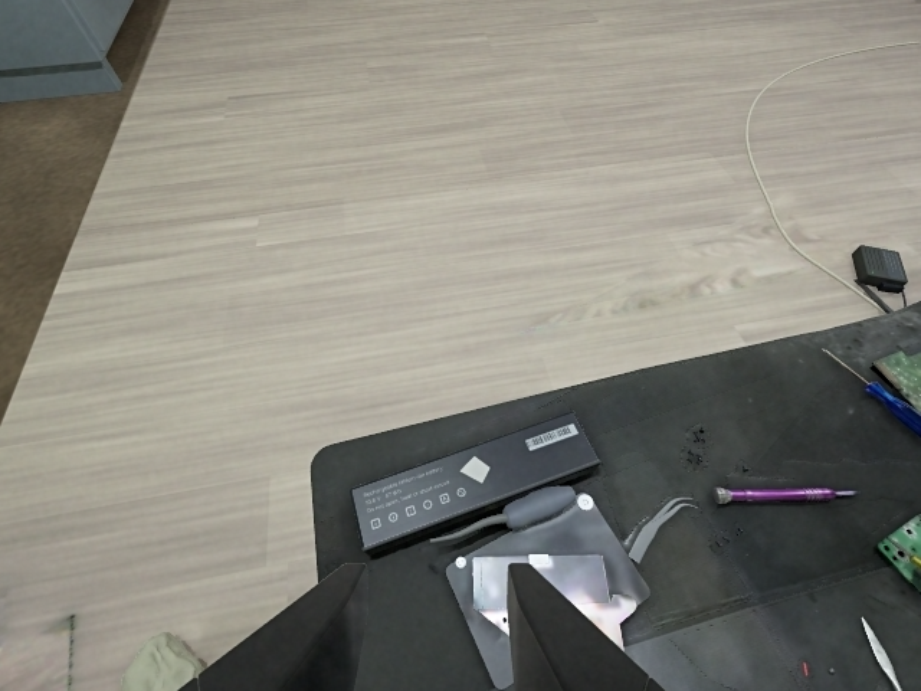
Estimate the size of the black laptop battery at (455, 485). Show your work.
Actual size ≈ 20.4 cm
Edge pixels: (357, 522), (588, 436)
Size in the image = √((588 − 357)² + (522 − 436)²) = 246 px
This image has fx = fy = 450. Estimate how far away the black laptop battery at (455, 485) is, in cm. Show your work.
Distance = focal length × actual size / size in the image = 450 × 20.4 / 246 = 37.3 cm
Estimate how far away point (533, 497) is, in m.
0.371
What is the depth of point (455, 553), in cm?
36.4
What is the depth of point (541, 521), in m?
0.371
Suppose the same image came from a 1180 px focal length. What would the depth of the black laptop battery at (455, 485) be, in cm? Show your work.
Distance = focal length × actual size / size in the image = 1180 × 20.4 / 246 = 97.9 cm
